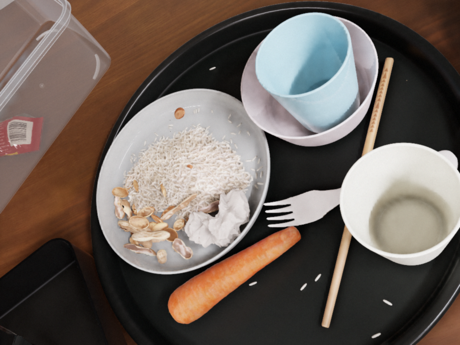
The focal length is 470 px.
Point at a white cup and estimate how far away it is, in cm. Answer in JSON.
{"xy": [395, 186], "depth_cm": 36.1}
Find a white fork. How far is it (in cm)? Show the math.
Location: (325, 200)
Edge pixels: (300, 194), (308, 223)
Size in the image = √((308 − 300)² + (223 − 194)²) = 30 px
True size ≈ 2.6 cm
Distance from the camera = focal length × true size / size in the image = 470 × 2.6 / 30 = 40.7 cm
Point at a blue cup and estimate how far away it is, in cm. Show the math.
Location: (319, 90)
Edge pixels: (280, 104), (349, 34)
Size in the image = √((349 − 280)² + (104 − 34)²) = 98 px
True size ≈ 7.1 cm
Distance from the camera = focal length × true size / size in the image = 470 × 7.1 / 98 = 34.1 cm
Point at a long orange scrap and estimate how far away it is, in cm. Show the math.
Location: (184, 300)
Edge pixels: (171, 315), (285, 228)
Size in the image = √((285 − 171)² + (315 − 228)²) = 143 px
True size ≈ 11.8 cm
Distance from the camera = focal length × true size / size in the image = 470 × 11.8 / 143 = 38.8 cm
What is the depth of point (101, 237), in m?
0.467
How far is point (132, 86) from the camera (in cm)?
55.0
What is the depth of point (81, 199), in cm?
52.0
